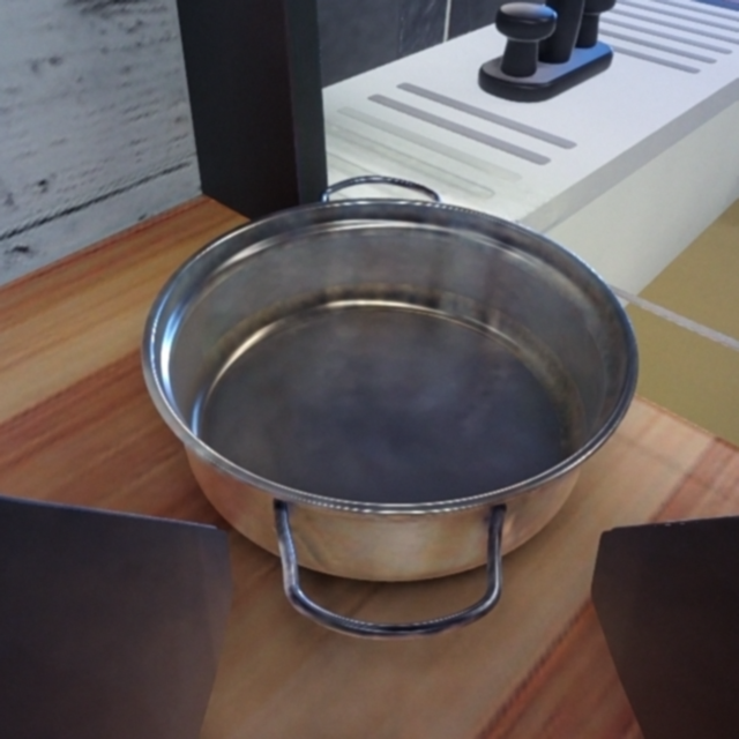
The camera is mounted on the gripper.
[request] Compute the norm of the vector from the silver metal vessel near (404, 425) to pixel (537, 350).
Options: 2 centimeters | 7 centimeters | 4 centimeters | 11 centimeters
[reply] 4 centimeters
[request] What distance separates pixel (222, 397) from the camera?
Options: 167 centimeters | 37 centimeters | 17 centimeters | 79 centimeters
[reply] 17 centimeters
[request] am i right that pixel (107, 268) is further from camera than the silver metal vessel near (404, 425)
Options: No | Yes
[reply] Yes
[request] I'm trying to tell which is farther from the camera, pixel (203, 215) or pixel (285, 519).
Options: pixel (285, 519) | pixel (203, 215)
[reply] pixel (203, 215)
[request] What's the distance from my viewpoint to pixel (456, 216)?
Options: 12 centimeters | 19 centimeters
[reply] 19 centimeters
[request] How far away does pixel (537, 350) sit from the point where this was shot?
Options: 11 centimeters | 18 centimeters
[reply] 18 centimeters
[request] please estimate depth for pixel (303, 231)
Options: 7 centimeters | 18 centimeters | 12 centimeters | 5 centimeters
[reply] 18 centimeters
